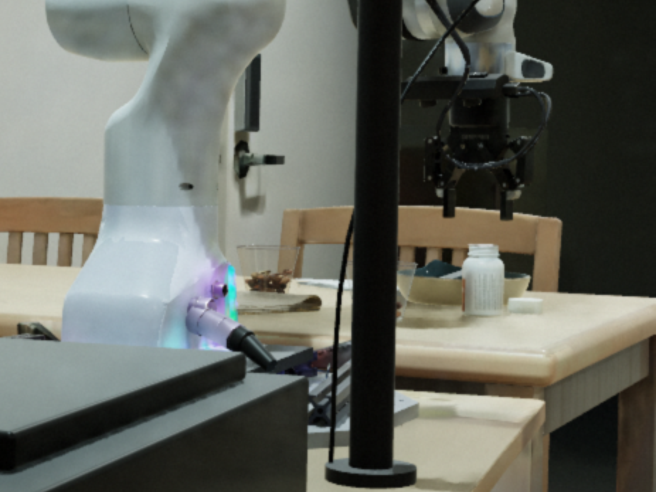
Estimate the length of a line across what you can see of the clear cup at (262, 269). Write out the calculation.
Physical span: about 7.2 cm
Edges: (241, 269), (294, 269)
Span in the image = 294 - 241 = 53 px
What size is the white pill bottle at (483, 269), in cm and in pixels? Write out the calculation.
Physical span: about 8.9 cm
Edges: (483, 243), (483, 317)
Span in the image = 317 - 243 = 74 px
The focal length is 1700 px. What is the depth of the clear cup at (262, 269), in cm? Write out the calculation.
Distance from the camera = focal length * physical span / span in the image = 1700 * 7.2 / 53 = 230.9 cm
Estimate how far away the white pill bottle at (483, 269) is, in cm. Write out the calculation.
Distance from the camera = focal length * physical span / span in the image = 1700 * 8.9 / 74 = 204.5 cm
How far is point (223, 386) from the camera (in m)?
1.031
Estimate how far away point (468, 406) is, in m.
1.590
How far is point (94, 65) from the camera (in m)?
3.631
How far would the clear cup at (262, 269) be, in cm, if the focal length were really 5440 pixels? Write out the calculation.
Distance from the camera = focal length * physical span / span in the image = 5440 * 7.2 / 53 = 739.0 cm
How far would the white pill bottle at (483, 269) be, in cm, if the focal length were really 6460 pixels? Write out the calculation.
Distance from the camera = focal length * physical span / span in the image = 6460 * 8.9 / 74 = 776.9 cm
